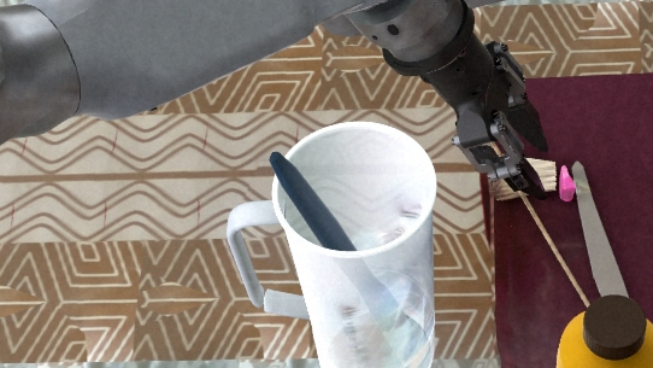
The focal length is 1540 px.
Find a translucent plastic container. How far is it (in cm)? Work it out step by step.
Pixel: (363, 307)
Opposite edges: (235, 261), (433, 264)
Apparent size = sqrt((433 - 235)**2 + (264 - 261)**2) = 198 px
True size ~ 13.8 cm
Depth = focal length * true size / apparent size = 1540 * 13.8 / 198 = 107.3 cm
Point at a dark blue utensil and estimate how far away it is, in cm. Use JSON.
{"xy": [322, 222], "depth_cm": 103.5}
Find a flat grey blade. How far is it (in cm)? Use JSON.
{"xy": [600, 253], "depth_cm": 121.9}
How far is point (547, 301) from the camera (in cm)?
120.4
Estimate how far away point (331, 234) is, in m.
1.046
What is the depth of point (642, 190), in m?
1.254
